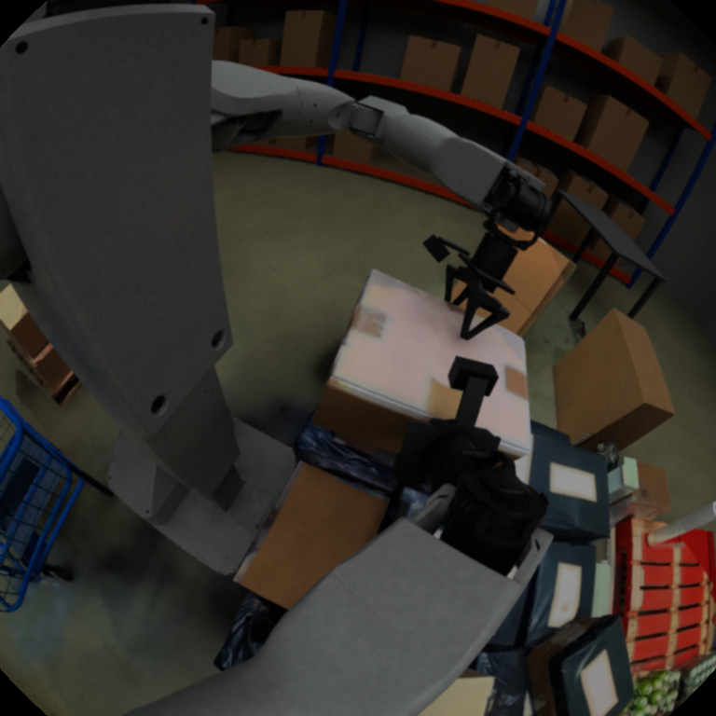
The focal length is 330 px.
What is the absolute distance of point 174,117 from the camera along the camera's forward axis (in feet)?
0.599

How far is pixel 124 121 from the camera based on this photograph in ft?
0.475

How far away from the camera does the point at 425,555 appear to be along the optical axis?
156 mm

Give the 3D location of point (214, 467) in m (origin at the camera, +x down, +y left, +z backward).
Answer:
(0.254, 0.332, -0.679)

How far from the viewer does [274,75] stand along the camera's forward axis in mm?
353

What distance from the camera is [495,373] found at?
0.975ft

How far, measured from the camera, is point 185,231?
0.266 metres

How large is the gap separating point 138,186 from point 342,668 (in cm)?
33.3

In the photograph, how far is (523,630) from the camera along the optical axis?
0.585 m

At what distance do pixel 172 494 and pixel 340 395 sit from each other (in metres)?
0.777

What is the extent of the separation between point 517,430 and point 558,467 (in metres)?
0.618

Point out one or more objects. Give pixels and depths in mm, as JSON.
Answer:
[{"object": "blue cart", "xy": [27, 462], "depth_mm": 391}, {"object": "wrapped parcel", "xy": [598, 636], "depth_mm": 421}]

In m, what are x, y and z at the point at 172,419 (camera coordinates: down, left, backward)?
(0.100, 0.298, -0.462)

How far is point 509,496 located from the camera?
0.177 m

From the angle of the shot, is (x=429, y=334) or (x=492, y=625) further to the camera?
(x=429, y=334)

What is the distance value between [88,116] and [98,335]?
0.174 meters

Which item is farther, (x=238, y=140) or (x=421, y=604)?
(x=238, y=140)

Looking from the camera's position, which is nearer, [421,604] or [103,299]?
[421,604]
